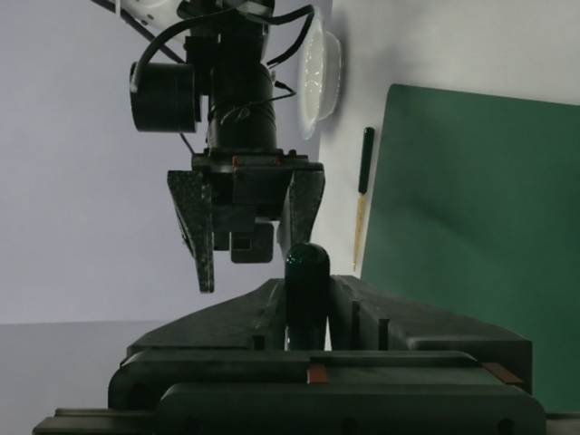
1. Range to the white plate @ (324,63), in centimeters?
57.1 centimeters
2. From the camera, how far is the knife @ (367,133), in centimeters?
47.8 centimeters
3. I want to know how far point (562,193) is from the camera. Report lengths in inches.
8.4 inches
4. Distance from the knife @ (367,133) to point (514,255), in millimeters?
266 millimeters
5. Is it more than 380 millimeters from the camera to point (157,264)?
yes
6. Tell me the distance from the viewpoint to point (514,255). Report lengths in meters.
0.248 meters
